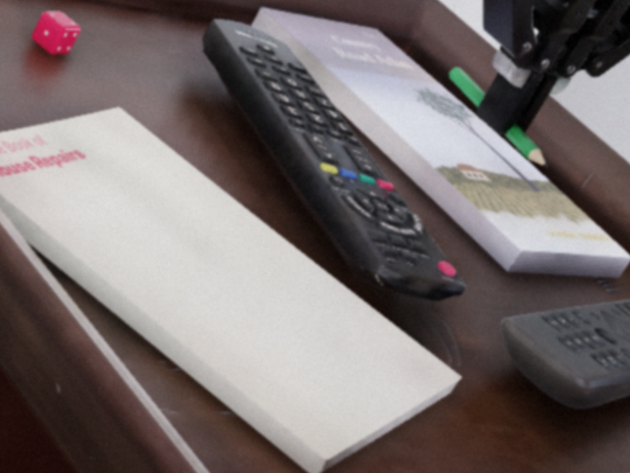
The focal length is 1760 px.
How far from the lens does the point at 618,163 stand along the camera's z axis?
990 millimetres

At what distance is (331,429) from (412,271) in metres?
0.13

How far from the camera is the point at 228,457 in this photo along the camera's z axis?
0.58 metres

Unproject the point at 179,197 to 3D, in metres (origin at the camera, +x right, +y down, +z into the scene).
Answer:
(-0.054, -0.016, 0.705)

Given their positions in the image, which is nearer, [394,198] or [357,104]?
[394,198]

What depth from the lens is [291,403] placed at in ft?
2.00

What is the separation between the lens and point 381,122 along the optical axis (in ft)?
2.94

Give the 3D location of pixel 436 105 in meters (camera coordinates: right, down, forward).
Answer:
(0.066, -0.071, 0.957)

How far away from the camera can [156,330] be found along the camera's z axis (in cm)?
61.1

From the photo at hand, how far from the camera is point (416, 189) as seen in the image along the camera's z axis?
878 mm

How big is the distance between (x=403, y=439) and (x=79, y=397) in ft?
0.51

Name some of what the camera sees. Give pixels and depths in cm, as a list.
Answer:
- black remote (336,161): 77.8 cm
- lavender book (435,137): 91.1 cm
- white book (198,283): 65.1 cm

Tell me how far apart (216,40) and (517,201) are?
173mm

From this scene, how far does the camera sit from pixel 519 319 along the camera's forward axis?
73.0cm

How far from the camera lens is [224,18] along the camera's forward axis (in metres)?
0.95

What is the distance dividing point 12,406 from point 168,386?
58mm
